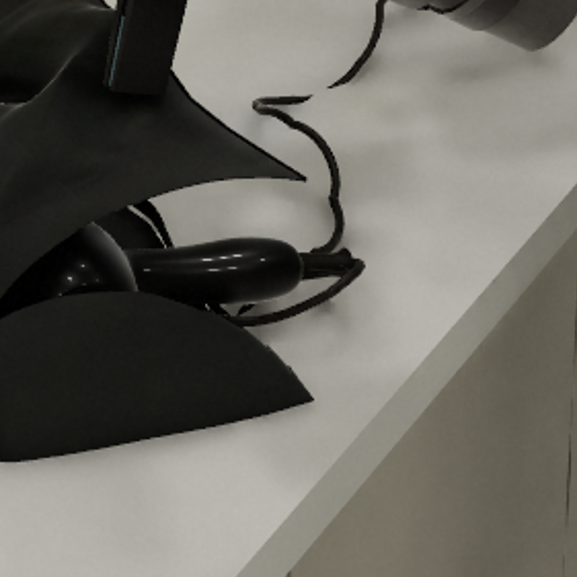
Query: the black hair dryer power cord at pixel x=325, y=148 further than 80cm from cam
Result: yes
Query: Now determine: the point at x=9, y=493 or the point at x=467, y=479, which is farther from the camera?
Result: the point at x=467, y=479
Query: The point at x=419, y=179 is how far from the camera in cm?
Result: 159cm
